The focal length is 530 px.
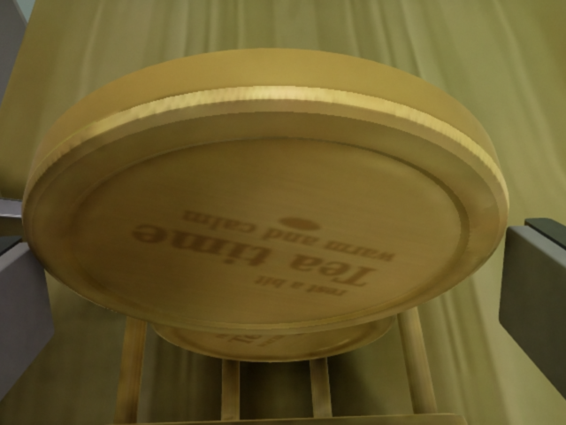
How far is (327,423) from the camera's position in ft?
0.445

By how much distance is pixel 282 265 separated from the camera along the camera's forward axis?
0.090 metres

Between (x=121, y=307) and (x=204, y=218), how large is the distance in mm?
37

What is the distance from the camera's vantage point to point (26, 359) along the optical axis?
8.0 cm

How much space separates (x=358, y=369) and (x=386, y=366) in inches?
0.46

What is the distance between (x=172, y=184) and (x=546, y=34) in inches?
12.78

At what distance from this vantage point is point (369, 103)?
5.8 centimetres

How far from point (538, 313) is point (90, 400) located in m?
0.185

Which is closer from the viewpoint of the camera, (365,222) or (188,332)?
(365,222)

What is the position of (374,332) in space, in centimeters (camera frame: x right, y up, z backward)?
(2.9, -3.8, -16.8)

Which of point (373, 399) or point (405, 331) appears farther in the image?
point (373, 399)

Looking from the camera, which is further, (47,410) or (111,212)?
(47,410)

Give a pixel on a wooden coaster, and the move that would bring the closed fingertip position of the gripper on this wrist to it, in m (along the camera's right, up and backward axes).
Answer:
(352, 148), offset (0.010, 0.019, 0.026)

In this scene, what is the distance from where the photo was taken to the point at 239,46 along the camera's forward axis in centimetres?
32.1

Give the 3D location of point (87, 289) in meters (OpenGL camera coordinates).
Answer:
(-0.035, -0.014, -0.094)

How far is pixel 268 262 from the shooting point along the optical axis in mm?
89

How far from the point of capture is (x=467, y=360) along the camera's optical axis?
21.8 centimetres

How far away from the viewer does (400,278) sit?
9.6cm
